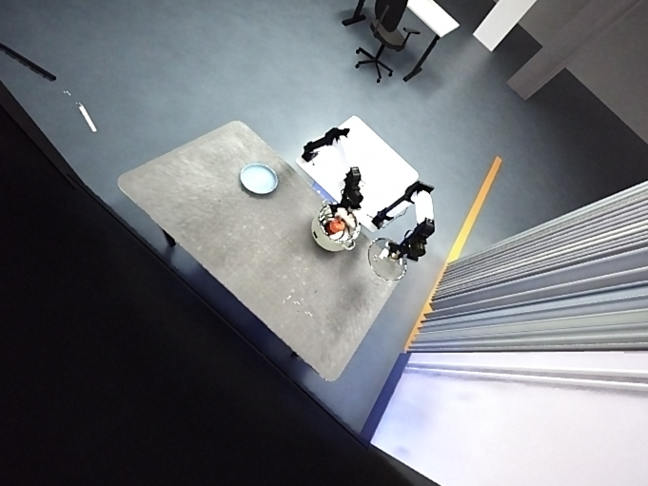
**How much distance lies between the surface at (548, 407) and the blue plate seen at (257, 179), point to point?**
1.71 metres

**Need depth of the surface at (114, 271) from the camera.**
1.65 metres

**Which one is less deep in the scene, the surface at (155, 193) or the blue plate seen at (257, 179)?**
The surface at (155, 193)

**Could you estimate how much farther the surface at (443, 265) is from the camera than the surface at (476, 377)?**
1.30 metres

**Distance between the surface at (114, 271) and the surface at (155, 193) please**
0.85 metres

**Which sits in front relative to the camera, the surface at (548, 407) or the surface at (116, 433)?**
The surface at (548, 407)

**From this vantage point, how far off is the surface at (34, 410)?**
1.30 metres

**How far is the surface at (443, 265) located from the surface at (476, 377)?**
1.47 metres

